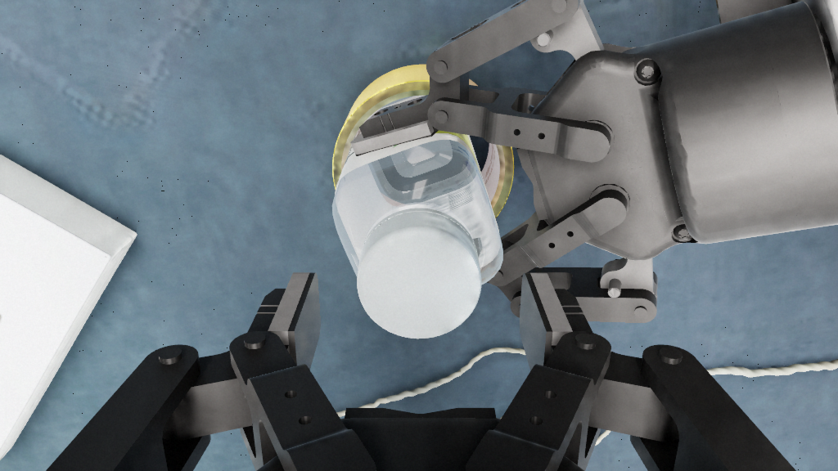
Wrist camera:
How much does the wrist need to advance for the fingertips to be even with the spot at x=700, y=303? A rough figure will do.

About 7 in along the axis.

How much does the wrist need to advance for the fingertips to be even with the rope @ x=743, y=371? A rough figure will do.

About 7 in along the axis.

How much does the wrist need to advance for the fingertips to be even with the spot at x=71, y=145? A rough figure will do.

About 7 in along the axis.

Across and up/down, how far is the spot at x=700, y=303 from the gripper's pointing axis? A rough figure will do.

The gripper should go 7 in right and 4 in down.

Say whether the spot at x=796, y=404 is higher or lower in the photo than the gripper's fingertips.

The spot at x=796, y=404 is lower in the photo.

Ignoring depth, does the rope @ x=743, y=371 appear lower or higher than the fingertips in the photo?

The rope @ x=743, y=371 is lower in the photo.

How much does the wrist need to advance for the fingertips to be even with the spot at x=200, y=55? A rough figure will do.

About 7 in along the axis.

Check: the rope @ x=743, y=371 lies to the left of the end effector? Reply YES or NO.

NO.

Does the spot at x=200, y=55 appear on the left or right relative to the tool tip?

Hmm, left.

